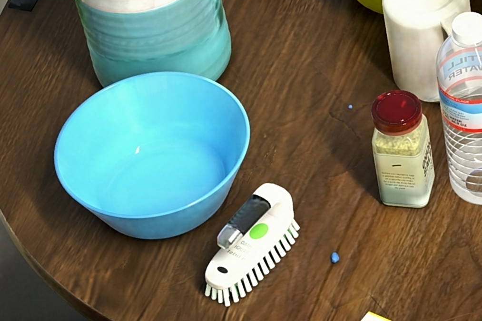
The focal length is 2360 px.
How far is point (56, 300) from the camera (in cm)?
315.7
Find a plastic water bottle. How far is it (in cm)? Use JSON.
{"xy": [474, 144], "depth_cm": 200.6}
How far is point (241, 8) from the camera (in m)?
2.286
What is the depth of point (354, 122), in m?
2.160
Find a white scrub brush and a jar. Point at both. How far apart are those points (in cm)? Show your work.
White scrub brush: pixel (244, 244), depth: about 203.6 cm
Jar: pixel (410, 172), depth: about 204.0 cm
Offset in the image plane: about 15.6 cm
Depth offset = 204.0 - 203.6 = 0.4 cm
Straight-line distance = sqrt(offset in the image plane^2 + depth offset^2) = sqrt(15.6^2 + 0.4^2) = 15.6 cm
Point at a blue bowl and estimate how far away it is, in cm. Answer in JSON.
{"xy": [183, 159], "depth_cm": 215.0}
